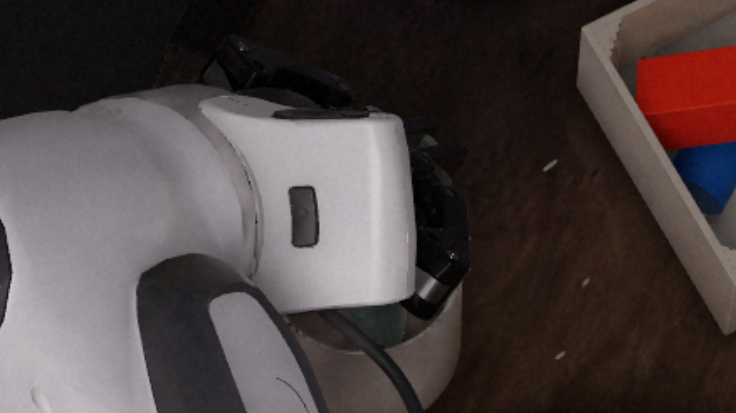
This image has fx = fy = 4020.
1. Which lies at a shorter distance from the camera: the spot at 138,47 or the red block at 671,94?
the red block at 671,94
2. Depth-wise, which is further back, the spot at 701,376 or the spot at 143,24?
the spot at 143,24
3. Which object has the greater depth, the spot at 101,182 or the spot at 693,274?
the spot at 693,274
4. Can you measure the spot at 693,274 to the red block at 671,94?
about 0.08m
